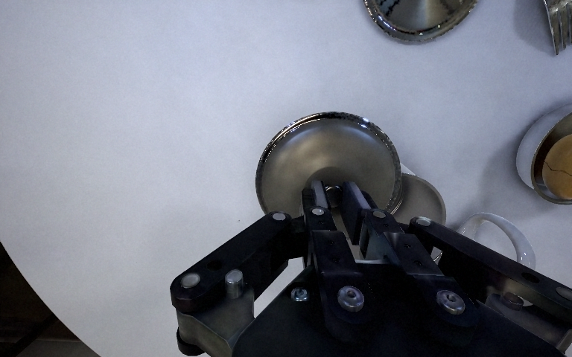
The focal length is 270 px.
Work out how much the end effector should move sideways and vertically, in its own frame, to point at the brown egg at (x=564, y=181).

22.0 centimeters right, 2.1 centimeters down.

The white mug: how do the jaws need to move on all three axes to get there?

16.8 centimeters right, 6.3 centimeters down, 2.8 centimeters forward.

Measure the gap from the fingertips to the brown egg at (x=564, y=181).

23.1 centimeters.

